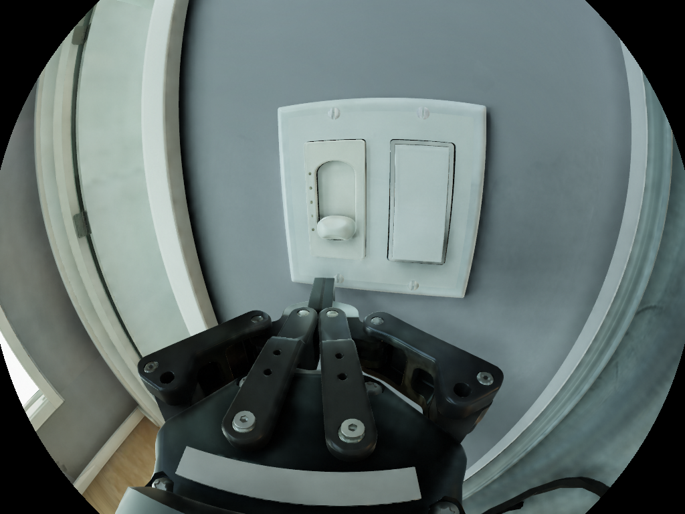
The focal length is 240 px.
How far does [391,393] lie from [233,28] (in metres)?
0.218

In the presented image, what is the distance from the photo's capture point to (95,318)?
0.578m

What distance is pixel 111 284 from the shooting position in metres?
0.635

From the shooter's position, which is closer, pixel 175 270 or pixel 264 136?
pixel 264 136

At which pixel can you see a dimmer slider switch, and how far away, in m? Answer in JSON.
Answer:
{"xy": [346, 223], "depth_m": 0.129}

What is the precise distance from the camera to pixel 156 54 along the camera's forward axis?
106 millimetres

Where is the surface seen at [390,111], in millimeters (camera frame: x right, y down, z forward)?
(24, -73, 106)

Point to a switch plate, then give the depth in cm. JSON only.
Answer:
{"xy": [352, 175], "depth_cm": 12.5}

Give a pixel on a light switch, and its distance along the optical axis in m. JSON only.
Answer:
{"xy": [419, 187], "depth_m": 0.116}

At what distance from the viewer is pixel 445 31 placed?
0.270 ft

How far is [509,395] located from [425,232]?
191mm

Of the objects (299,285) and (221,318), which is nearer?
(299,285)

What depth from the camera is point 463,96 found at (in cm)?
9.7

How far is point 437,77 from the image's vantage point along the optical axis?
0.096 meters

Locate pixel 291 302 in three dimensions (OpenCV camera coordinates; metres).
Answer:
(-0.038, 0.033, 0.176)

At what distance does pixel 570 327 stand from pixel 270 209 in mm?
245

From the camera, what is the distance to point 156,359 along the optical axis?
0.063m

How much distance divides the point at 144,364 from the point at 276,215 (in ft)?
0.375

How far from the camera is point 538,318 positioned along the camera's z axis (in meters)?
0.133

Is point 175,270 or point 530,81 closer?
point 530,81
